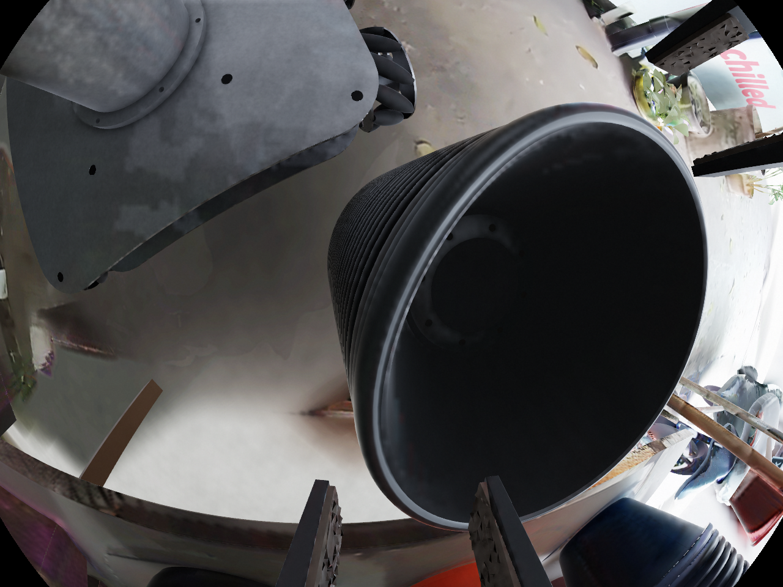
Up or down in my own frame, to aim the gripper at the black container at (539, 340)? Down
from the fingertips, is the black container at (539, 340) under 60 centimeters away Yep
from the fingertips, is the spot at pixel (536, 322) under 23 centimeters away Nope
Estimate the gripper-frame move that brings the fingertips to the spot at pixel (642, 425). Right 23.0 centimeters / down 7.9 centimeters / forward 11.1 centimeters
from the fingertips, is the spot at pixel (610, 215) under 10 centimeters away Nope
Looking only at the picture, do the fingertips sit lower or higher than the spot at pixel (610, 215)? Lower
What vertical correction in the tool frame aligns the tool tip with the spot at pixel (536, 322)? Down 1.9 centimeters
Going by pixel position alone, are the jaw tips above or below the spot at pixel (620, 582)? Above
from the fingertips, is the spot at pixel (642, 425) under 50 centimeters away Yep
